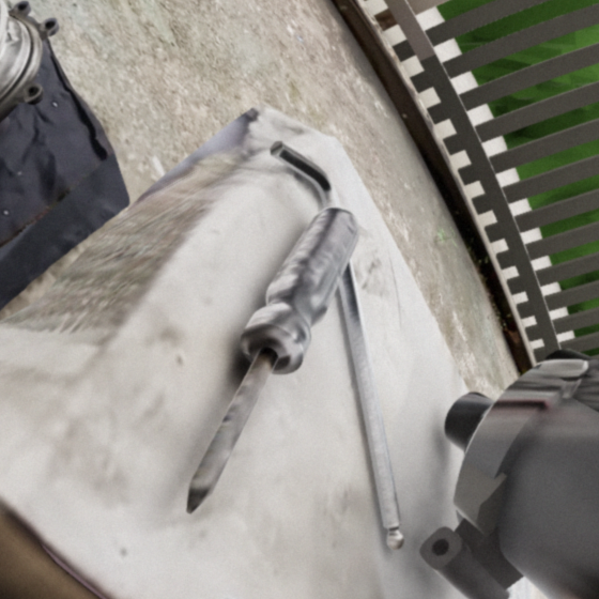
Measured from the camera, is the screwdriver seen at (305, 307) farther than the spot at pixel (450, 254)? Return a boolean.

False

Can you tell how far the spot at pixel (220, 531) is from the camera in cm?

14.1

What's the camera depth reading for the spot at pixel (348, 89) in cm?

115.7

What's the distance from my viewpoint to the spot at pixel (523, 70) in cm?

134.4

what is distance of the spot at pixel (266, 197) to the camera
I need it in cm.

22.5

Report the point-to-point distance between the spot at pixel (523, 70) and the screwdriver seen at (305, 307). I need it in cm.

155.9

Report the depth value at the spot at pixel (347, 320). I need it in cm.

24.5

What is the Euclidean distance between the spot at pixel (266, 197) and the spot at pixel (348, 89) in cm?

106.0

